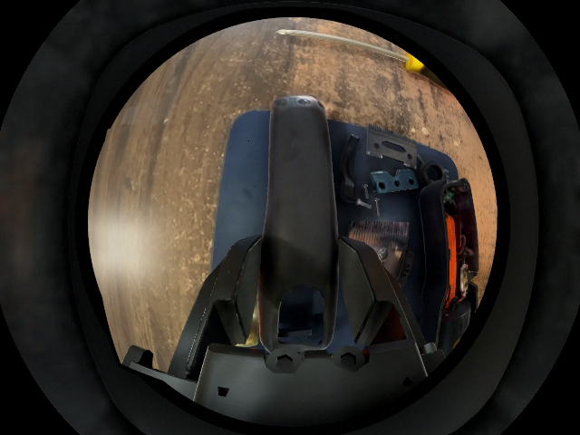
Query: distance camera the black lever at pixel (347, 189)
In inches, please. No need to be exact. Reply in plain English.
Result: Looks like 5 in.
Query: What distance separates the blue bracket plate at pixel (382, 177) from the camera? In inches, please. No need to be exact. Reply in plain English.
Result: It's roughly 5 in from the lens.
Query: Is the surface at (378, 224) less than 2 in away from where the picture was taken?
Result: no
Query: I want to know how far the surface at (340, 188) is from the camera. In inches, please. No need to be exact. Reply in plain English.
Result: Roughly 5 in from the viewpoint.
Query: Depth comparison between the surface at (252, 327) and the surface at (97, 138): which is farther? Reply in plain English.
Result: The surface at (252, 327), by depth.
